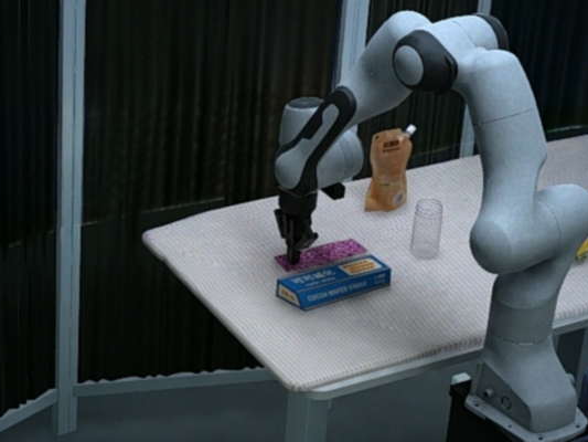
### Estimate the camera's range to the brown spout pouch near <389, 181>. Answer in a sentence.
In camera coordinates, the brown spout pouch near <389, 181> has a depth of 349 cm.

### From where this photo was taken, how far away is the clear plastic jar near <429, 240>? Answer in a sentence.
Measured from the camera, the clear plastic jar near <429, 240> is 335 cm away.

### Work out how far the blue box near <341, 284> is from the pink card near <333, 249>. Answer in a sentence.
The distance separating the blue box near <341, 284> and the pink card near <333, 249> is roughly 18 cm.

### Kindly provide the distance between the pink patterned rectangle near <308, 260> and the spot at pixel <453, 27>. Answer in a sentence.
In the real scene, the pink patterned rectangle near <308, 260> and the spot at pixel <453, 27> are separated by 72 cm, point to point.

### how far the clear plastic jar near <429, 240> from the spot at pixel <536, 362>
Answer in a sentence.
The distance from the clear plastic jar near <429, 240> to the spot at pixel <536, 362> is 56 cm.

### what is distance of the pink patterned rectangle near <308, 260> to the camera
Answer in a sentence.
As far as I can tell, the pink patterned rectangle near <308, 260> is 332 cm from the camera.

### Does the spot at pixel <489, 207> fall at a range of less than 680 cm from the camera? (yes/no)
Yes

